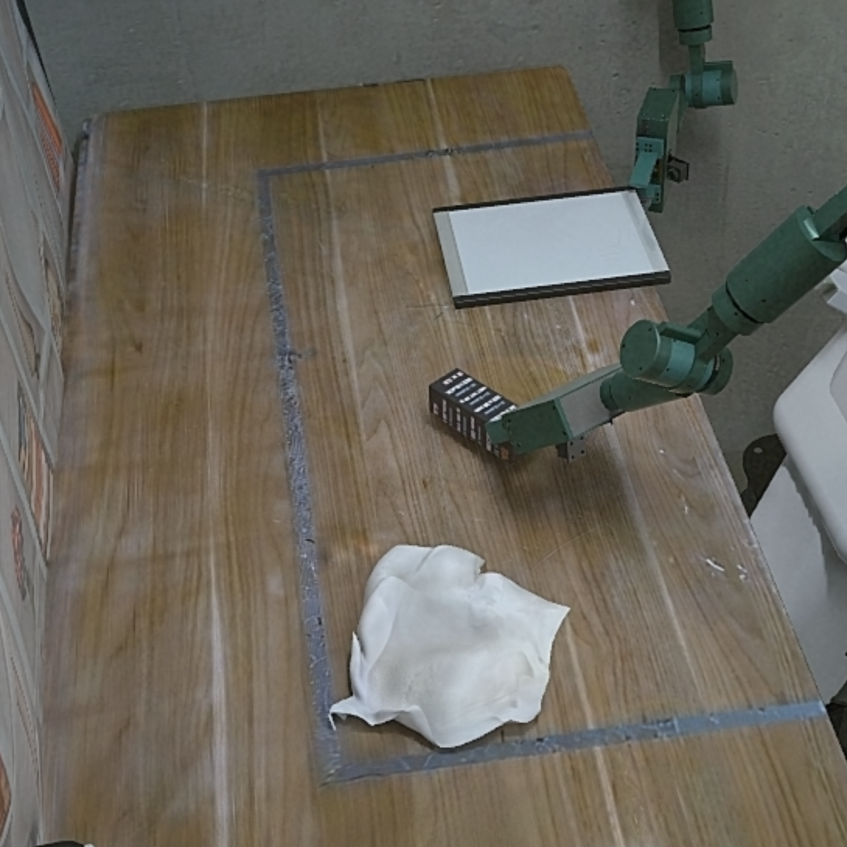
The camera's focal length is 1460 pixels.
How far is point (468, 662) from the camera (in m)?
1.400
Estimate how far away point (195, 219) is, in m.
1.994
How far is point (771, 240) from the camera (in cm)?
122.8
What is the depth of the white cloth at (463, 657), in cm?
140.1
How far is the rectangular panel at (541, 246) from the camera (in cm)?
191.9
